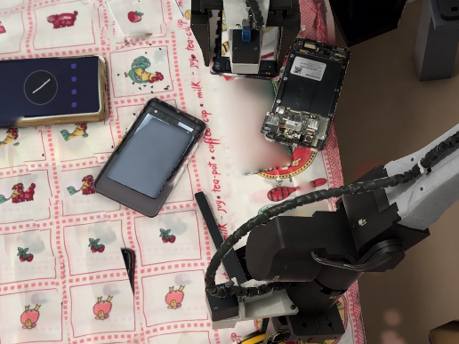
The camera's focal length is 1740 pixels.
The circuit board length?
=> Approximately 0.06 meters.
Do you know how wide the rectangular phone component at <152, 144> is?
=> Approximately 0.08 meters.
